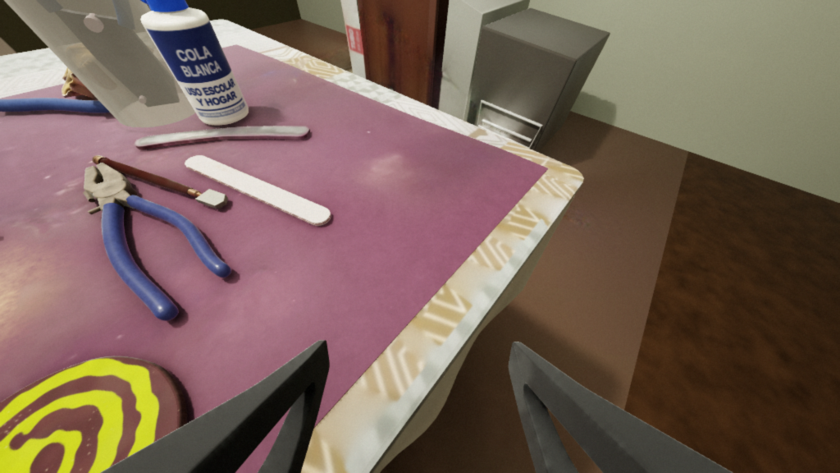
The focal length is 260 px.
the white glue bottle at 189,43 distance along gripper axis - 0.228 metres.
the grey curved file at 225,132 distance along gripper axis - 0.245 metres.
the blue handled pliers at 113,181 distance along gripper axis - 0.155 metres.
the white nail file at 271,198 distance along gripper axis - 0.156 metres.
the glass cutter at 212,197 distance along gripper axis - 0.150 metres.
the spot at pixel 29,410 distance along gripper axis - 0.013 metres.
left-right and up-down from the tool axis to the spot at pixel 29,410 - 0.203 metres to the left, 0.051 metres down.
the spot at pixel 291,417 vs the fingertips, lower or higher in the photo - Lower.
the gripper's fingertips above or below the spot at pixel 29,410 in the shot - Above.
